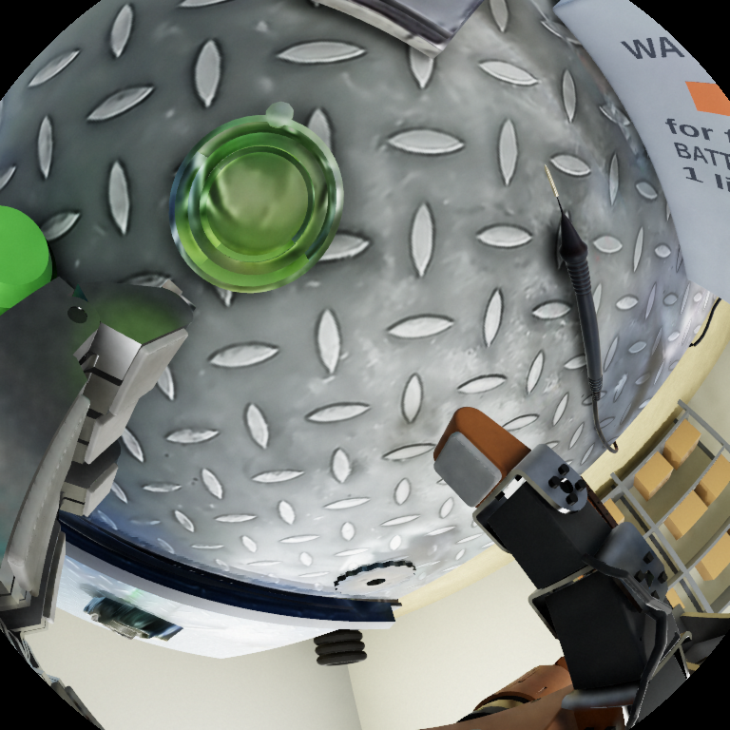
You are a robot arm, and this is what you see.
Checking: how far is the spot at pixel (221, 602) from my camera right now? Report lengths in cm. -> 17.6
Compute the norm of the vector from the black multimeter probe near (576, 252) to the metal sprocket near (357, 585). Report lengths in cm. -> 28.6
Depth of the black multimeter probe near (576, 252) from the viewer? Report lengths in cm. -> 9.7
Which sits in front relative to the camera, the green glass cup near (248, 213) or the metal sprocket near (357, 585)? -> green glass cup
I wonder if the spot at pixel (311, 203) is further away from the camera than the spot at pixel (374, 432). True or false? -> False.
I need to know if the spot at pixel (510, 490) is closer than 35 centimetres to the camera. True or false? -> True.
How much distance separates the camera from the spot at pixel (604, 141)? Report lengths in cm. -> 8.4
